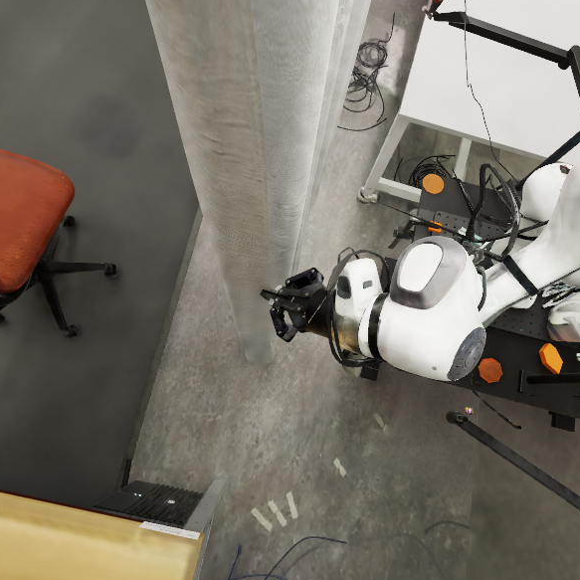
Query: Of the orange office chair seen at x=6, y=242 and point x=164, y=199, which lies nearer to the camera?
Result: The orange office chair seen at x=6, y=242 is closer to the camera.
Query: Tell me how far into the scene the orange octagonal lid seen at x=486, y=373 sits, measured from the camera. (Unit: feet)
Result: Close to 3.6ft.
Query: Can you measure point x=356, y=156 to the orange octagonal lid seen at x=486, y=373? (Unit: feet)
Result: Around 4.8ft.
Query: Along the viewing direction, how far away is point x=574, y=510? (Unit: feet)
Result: That's 6.0ft.
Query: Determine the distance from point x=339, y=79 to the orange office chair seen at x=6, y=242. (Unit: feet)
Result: Close to 4.1ft.
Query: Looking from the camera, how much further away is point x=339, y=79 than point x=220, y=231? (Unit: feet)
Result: Point x=339, y=79 sits 1.4ft further back.
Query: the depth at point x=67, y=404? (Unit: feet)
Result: Around 6.0ft.
